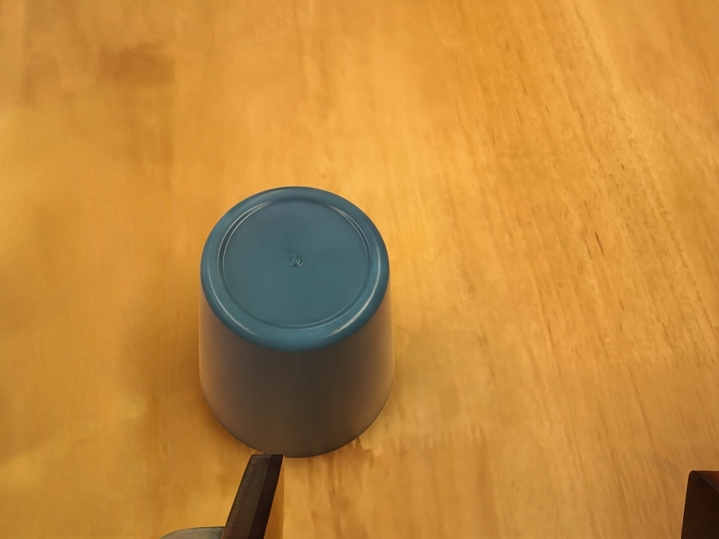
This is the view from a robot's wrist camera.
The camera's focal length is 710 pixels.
The camera's distance to point (91, 428) is greater than its distance to point (232, 266) by 0.056 metres.
The picture puts point (149, 14) at a depth of 0.371 metres.
The picture puts point (596, 109) at a depth of 0.360 metres.
